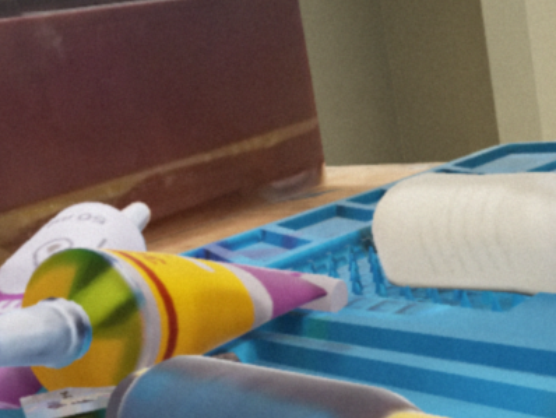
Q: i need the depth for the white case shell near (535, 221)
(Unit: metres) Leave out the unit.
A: 0.201
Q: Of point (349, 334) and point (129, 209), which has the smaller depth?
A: point (349, 334)
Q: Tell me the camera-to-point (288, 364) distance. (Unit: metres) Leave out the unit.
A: 0.192
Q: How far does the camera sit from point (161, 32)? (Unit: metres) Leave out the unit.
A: 0.382
